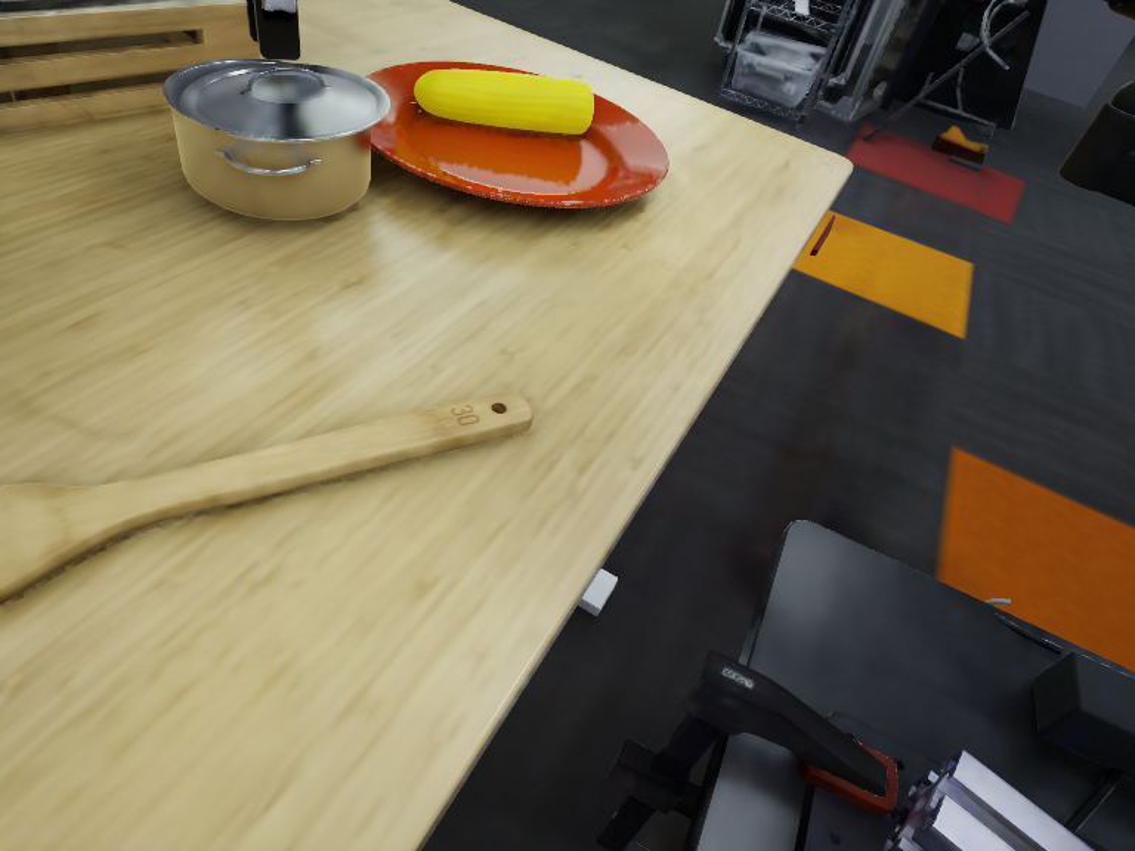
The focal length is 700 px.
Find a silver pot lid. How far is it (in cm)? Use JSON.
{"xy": [217, 98], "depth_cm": 42.0}
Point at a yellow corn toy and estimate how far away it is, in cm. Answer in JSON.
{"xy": [457, 95], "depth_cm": 56.2}
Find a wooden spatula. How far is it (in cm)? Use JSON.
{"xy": [68, 534], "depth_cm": 25.0}
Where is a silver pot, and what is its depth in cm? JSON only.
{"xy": [254, 178], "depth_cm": 40.8}
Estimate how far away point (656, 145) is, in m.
0.588
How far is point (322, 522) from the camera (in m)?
0.287
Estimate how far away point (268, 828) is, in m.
0.208
